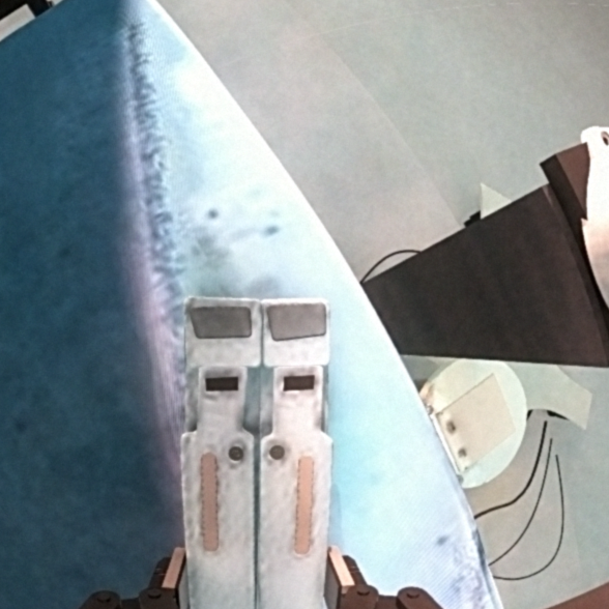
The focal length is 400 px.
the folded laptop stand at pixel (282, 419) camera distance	15.3 cm
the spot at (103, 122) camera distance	20.7 cm
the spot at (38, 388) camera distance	18.6 cm
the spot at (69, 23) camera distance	21.1 cm
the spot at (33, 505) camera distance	17.7 cm
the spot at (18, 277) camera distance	19.1 cm
